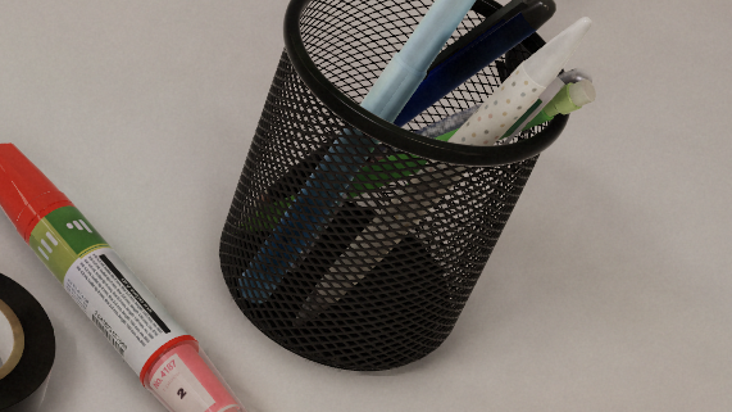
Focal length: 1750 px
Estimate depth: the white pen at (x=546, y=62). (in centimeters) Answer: approx. 49.9 cm
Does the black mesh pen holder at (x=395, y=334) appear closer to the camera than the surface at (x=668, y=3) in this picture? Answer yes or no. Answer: yes
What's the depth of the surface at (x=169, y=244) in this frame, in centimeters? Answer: approx. 58.5 cm
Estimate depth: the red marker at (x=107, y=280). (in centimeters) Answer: approx. 53.7 cm
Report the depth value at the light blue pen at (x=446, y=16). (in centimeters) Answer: approx. 52.1 cm
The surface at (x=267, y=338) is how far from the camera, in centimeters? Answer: approx. 56.7 cm
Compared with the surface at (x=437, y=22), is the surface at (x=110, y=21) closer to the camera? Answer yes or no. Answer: no
